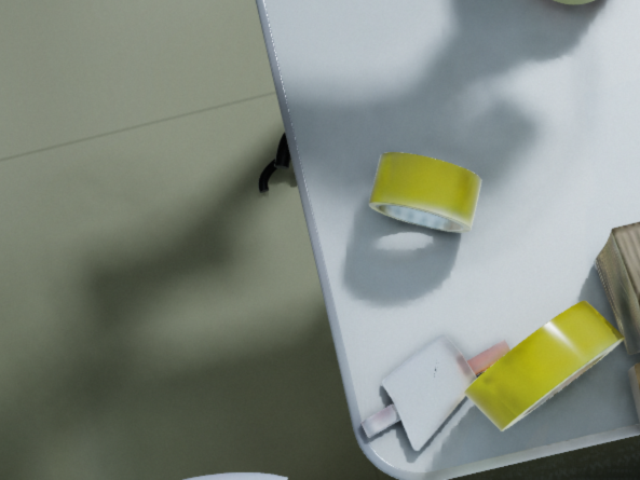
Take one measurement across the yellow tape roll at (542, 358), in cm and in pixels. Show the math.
True span ≈ 12.9 cm
Edge pixels: (481, 411), (604, 317)
Span in pixels = sqrt((604 - 481)^2 + (411 - 317)^2) = 155 px
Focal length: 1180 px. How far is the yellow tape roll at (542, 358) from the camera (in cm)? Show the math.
Distance from the camera = focal length * true span / span in pixels = 1180 * 12.9 / 155 = 98.2 cm
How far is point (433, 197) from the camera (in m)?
1.027
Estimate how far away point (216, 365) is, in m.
1.841
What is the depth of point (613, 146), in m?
1.117
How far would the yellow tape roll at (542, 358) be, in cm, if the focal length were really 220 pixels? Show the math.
Distance from the camera = focal length * true span / span in pixels = 220 * 12.9 / 155 = 18.3 cm
